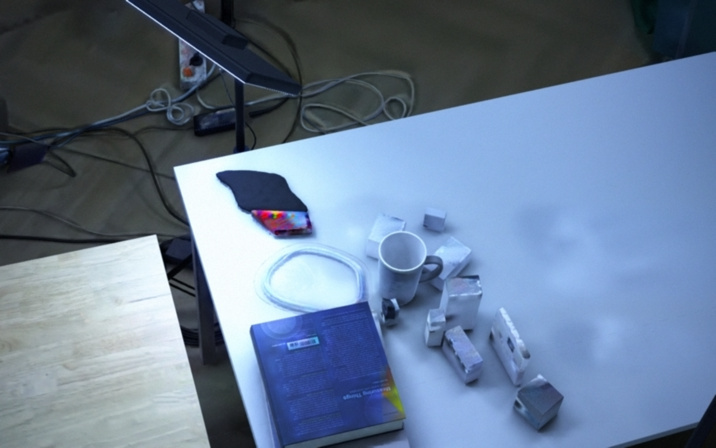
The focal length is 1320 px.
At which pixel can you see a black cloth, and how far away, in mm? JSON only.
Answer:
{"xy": [269, 187], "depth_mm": 2553}

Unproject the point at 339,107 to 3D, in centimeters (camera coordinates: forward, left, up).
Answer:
(364.9, 5.0, 32.2)

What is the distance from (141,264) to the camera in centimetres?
250.9

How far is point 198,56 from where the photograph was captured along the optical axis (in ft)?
11.950

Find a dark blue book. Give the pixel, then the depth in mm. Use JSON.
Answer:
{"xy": [309, 372], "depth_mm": 2264}

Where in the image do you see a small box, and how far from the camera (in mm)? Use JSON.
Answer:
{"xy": [458, 350], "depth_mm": 2321}

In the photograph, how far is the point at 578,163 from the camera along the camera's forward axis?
2660 millimetres

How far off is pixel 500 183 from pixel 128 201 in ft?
3.900

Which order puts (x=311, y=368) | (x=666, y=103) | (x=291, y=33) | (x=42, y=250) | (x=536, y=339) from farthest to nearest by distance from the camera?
(x=291, y=33)
(x=42, y=250)
(x=666, y=103)
(x=536, y=339)
(x=311, y=368)

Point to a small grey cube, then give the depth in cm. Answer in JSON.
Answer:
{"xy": [533, 396], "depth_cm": 227.7}

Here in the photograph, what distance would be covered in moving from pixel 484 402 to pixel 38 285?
855mm

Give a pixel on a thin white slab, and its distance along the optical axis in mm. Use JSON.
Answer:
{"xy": [501, 339], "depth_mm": 2349}

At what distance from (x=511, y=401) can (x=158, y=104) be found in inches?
63.50

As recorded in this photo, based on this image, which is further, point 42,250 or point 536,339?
point 42,250

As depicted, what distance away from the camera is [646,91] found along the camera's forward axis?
9.136 ft

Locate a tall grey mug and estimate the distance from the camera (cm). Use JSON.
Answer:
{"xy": [397, 260], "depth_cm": 243.9}

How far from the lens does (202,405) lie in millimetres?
3097

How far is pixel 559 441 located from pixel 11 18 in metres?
2.205

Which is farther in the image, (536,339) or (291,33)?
(291,33)

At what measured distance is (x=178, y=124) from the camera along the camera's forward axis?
3.564 metres

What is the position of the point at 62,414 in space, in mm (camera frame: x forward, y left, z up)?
(2315, 518, -333)

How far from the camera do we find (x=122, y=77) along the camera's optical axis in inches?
144.28

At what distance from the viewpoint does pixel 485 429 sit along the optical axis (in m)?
2.305
